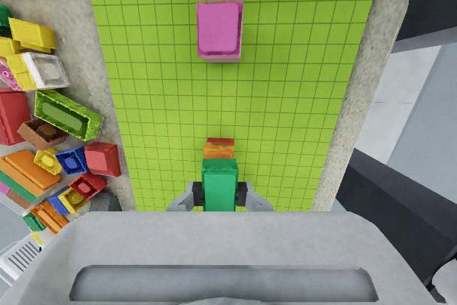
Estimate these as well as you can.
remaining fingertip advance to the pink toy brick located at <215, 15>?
1.2 cm
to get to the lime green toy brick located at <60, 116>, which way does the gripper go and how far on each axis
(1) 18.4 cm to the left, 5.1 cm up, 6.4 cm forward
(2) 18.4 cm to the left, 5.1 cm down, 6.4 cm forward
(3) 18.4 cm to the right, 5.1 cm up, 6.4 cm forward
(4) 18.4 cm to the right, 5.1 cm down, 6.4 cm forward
1
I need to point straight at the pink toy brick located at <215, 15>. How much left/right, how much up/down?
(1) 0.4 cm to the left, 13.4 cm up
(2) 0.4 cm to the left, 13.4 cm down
1
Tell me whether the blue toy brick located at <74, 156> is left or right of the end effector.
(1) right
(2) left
2
